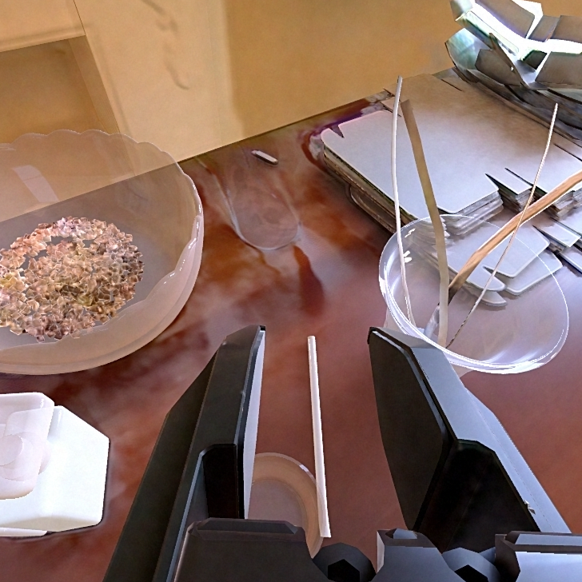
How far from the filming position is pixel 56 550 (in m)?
0.188

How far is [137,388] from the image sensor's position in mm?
244

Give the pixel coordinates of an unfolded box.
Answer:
(580, 70)

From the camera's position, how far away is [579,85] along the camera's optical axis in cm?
38.9

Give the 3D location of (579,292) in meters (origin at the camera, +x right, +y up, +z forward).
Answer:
(0.245, -0.003, 0.318)

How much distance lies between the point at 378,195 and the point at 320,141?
0.419 ft

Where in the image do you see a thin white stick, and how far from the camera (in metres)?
[318,472], 0.215 metres

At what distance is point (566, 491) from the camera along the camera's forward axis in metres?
0.223

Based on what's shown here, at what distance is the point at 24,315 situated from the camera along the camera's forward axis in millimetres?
253

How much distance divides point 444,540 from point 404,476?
0.012 metres

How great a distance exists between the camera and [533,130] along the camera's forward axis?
0.410m

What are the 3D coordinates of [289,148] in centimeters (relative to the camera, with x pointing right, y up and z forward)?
(-0.4, 15.8, 41.7)

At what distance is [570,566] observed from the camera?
2.6 centimetres

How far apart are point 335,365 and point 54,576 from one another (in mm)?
200

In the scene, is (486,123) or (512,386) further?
(486,123)

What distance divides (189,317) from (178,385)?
5.5 cm

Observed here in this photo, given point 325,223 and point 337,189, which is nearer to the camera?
point 325,223

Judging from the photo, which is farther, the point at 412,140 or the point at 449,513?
the point at 412,140

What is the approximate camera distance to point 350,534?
20.1cm
